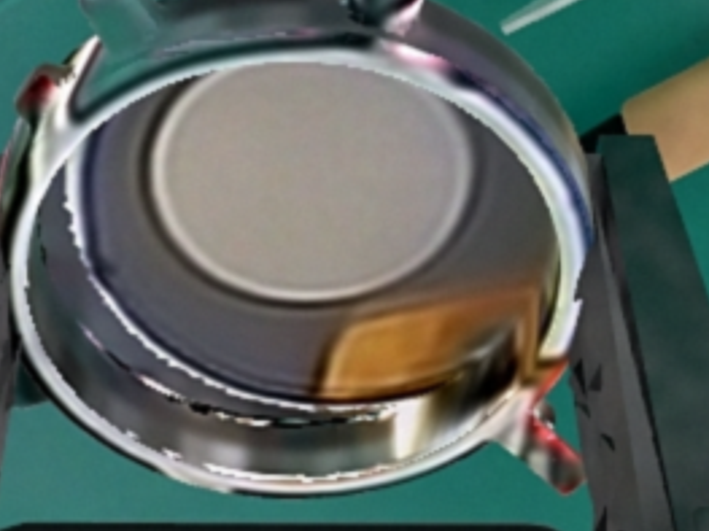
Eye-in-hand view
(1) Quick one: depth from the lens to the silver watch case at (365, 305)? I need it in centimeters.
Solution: It's about 14 centimeters away.
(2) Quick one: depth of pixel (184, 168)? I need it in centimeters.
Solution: It's about 13 centimeters away.
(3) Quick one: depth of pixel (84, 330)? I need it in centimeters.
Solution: It's about 14 centimeters away.
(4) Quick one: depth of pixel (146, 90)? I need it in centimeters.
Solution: It's about 12 centimeters away.
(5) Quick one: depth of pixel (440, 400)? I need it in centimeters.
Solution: It's about 15 centimeters away.
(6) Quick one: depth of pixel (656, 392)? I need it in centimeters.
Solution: It's about 12 centimeters away.
